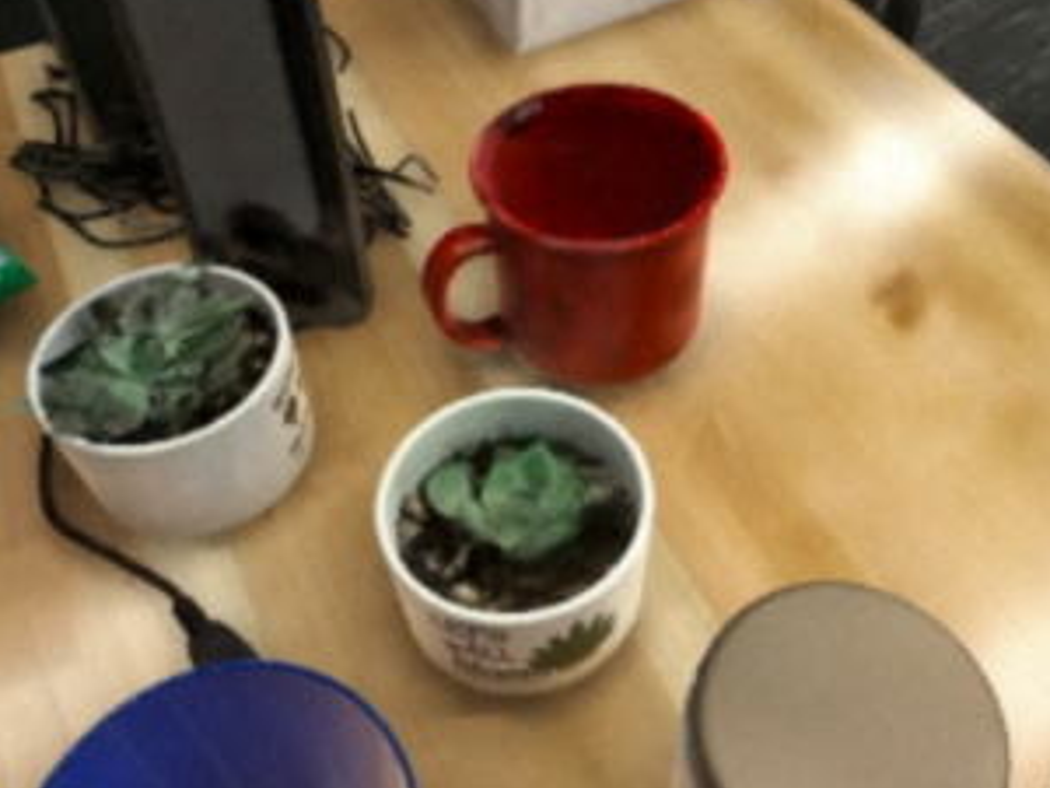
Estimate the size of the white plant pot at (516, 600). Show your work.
Actual size ≈ 9.2 cm
Opposite edges: (514, 388), (514, 693)
Apparent size = 693 − 388 = 305 px
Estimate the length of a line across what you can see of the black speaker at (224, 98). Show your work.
Actual size ≈ 6.9 cm
Opposite edges: (147, 124), (332, 63)
Apparent size = √((332 − 147)² + (124 − 63)²) = 195 px
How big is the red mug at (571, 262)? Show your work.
Actual size ≈ 11.2 cm
Opposite edges: (536, 370), (631, 84)
Apparent size = √((631 − 536)² + (370 − 84)²) = 301 px
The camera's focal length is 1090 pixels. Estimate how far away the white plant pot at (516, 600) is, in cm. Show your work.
Depth = focal length × actual size / apparent size = 1090 × 9.2 / 305 = 32.9 cm
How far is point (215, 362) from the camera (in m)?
0.356
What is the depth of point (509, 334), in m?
0.406
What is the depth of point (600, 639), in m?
0.321
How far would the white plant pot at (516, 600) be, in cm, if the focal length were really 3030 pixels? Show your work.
Depth = focal length × actual size / apparent size = 3030 × 9.2 / 305 = 91.4 cm
